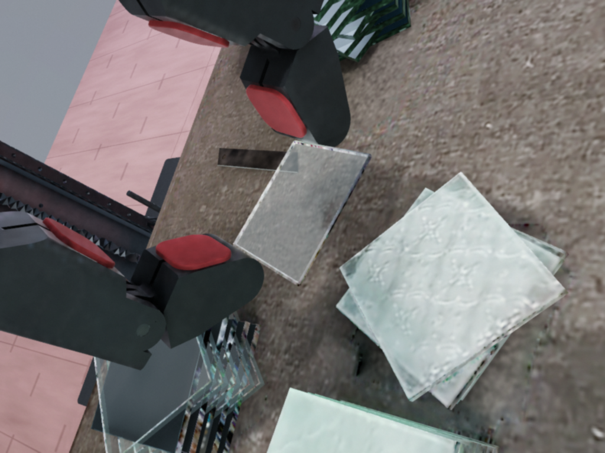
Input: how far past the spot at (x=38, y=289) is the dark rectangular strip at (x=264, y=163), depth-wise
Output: 23.9 centimeters.
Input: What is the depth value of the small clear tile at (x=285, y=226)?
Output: 25.3 centimeters.
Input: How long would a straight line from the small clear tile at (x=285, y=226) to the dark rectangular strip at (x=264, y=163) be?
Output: 19.7 centimeters.
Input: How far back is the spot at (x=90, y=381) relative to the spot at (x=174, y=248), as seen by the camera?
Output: 74.4 centimeters.
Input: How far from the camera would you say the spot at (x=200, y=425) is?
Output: 32.9 centimeters.
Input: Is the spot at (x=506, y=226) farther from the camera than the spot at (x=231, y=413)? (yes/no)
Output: No.
